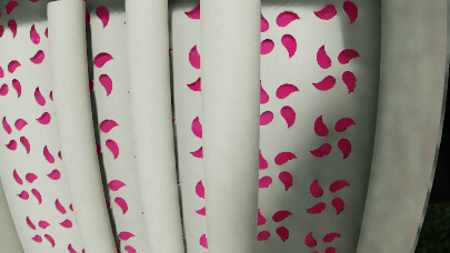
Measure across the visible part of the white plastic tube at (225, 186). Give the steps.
Real size ≈ 1.7 cm
Opposite edges: (204, 186), (258, 186)
Apparent size = 258 - 204 = 54 px
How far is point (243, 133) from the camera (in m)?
0.088
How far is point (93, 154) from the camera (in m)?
0.133
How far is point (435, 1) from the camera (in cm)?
8.5
